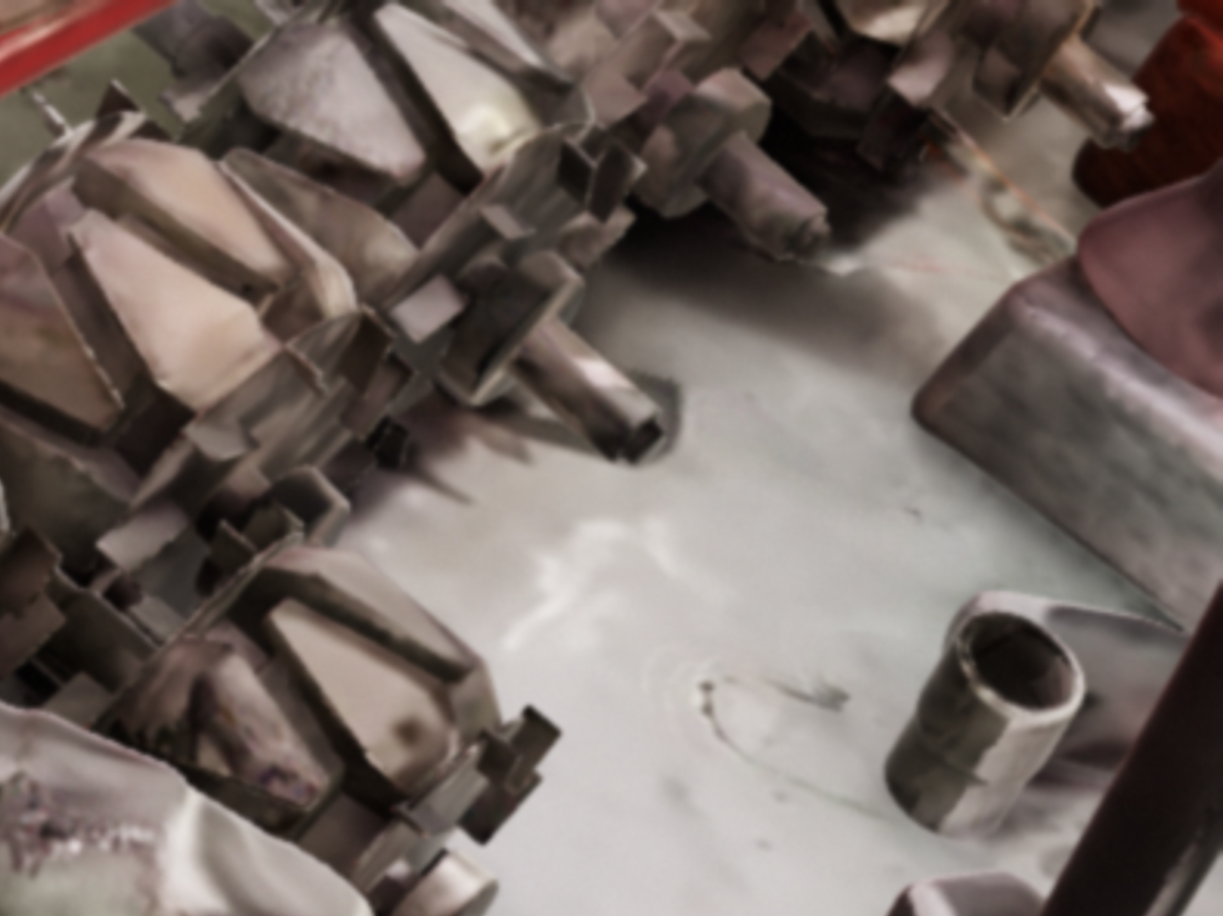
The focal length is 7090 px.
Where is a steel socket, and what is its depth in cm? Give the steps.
Pixel: (967, 796)
Endpoints: (919, 825), (1043, 628)
Apparent size = √((1043 − 919)² + (825 − 628)²) = 233 px
Real size ≈ 4.8 cm
Depth = focal length × real size / apparent size = 7090 × 4.8 / 233 = 146.1 cm
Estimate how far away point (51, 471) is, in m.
1.337
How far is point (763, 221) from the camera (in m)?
1.496
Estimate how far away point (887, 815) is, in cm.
145.5
